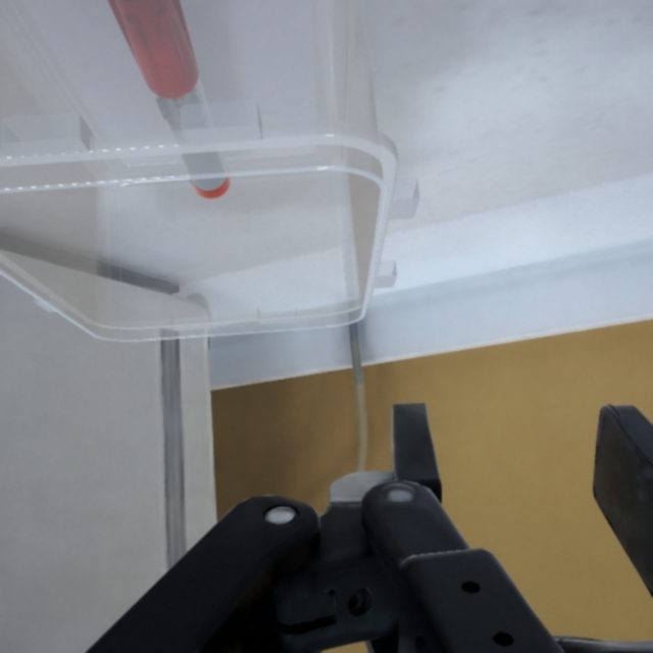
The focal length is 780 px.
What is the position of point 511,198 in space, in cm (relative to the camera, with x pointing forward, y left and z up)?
(42.9, -10.2, 7.1)

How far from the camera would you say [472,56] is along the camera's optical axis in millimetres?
285

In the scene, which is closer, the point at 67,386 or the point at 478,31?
the point at 478,31

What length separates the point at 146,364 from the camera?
48.4 cm

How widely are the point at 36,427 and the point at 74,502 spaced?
4.7cm

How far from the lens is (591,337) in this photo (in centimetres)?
55.9

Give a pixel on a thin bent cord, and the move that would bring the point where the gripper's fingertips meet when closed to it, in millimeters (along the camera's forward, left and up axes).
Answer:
[354,354], offset (434, 17, 3)

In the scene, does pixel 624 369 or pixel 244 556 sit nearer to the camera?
pixel 244 556

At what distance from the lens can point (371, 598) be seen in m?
0.117

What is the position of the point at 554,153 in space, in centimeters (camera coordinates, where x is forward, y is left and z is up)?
(37.4, -11.0, 8.3)

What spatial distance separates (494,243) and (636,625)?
27.0cm

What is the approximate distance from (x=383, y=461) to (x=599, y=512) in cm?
16.7

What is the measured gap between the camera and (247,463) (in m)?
0.680

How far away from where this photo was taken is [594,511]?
21.23 inches

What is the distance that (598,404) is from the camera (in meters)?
0.549

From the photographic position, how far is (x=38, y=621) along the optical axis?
383 mm

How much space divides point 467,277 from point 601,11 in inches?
12.81

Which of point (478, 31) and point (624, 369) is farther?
point (624, 369)
